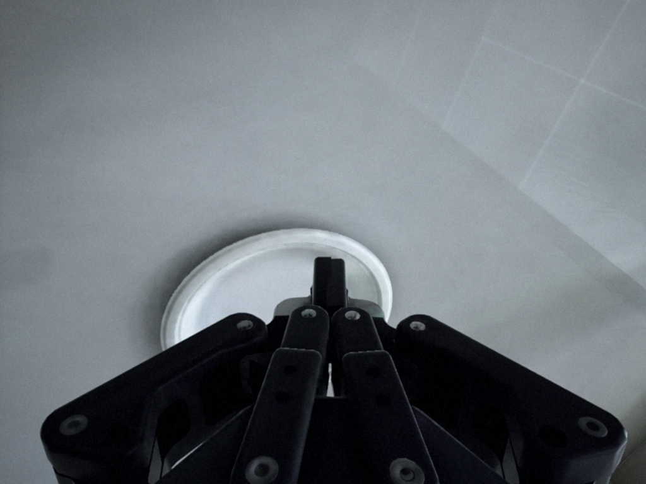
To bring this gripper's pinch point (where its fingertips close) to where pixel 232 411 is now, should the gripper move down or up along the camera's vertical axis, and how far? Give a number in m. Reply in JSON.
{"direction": "down", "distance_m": 0.034}

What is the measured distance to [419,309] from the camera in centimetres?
36.0

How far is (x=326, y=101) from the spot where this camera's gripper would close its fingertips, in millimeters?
104

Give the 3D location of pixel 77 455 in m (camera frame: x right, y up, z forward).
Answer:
(-0.049, -0.043, 0.092)

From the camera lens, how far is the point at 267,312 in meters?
0.312

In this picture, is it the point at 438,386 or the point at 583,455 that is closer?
the point at 583,455

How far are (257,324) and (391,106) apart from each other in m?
0.164

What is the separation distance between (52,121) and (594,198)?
0.352m

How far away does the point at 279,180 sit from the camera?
258 mm

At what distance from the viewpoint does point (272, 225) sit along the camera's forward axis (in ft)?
0.898

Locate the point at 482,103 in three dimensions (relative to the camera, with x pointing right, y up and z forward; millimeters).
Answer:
(92, 80, 266)

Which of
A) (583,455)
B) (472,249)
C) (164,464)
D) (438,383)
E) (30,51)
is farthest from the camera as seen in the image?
(472,249)

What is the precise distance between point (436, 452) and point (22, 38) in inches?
8.32

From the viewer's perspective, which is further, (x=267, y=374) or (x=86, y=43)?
(x=86, y=43)

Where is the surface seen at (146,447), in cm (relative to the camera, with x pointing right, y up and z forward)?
(-3.7, -4.3, 9.7)

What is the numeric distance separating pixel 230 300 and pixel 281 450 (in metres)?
0.216

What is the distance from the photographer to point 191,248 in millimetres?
267

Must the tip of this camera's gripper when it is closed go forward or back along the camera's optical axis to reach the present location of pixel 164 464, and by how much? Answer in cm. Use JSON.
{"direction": "back", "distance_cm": 7.0}

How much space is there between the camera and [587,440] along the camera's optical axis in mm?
94

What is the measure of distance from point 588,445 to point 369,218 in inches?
8.21

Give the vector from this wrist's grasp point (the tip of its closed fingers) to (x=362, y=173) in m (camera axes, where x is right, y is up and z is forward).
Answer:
(0.021, 0.055, 0.088)

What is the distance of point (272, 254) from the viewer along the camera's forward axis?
0.933ft

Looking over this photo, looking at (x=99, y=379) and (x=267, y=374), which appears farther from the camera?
(x=99, y=379)

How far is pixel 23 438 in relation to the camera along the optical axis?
317mm

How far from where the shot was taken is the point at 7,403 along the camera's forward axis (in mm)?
295

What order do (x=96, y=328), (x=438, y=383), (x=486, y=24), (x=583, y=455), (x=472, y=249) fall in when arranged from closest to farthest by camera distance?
1. (x=583, y=455)
2. (x=438, y=383)
3. (x=486, y=24)
4. (x=96, y=328)
5. (x=472, y=249)

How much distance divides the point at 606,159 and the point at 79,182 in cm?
33.3
